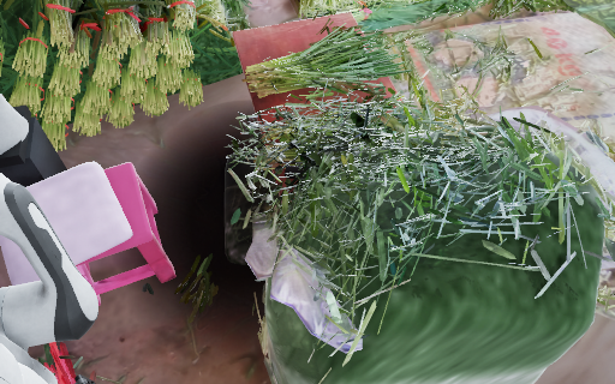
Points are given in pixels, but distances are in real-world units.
- The spot at (500, 191) and the spot at (518, 223): distance? Reply in plain English.
- Close to 0.050 meters.
- I want to know how far the spot at (518, 223) is from the camera. Reply in plain English.
- Depth: 0.602 meters.
- Need depth of the spot at (326, 366) from the camera. Reply in plain English.
- 0.692 meters from the camera.
- How far away from the viewer does the spot at (396, 48) sit? Reply in plain English.
- It's 1.746 meters away.
